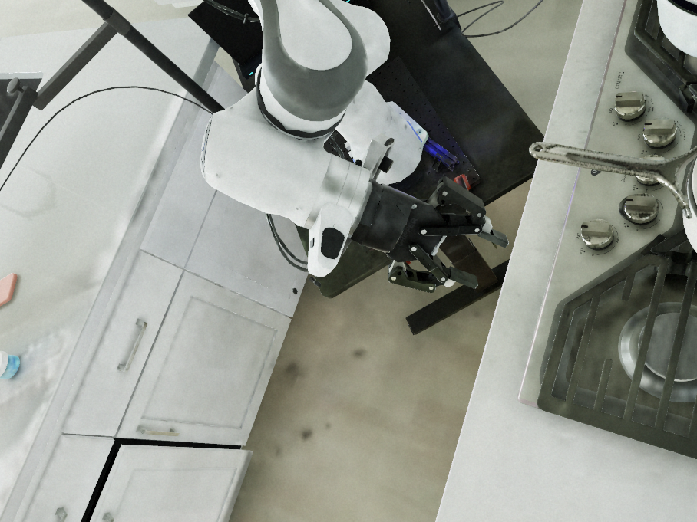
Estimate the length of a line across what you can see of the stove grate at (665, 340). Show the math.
Real size ≈ 25.0 cm
Edges: (634, 439), (692, 259)
Size in pixels = sqrt((692 - 634)^2 + (439 - 259)^2) = 189 px
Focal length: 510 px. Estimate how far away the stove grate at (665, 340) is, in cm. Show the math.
Distance from the camera = focal length * real size / size in pixels = 510 * 25.0 / 189 = 67.5 cm
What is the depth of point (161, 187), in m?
1.424
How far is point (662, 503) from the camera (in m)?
0.645
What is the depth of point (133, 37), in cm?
107.4
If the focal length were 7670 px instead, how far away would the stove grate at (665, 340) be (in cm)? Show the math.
Distance from the camera = focal length * real size / size in pixels = 7670 * 25.0 / 189 = 1014.6 cm
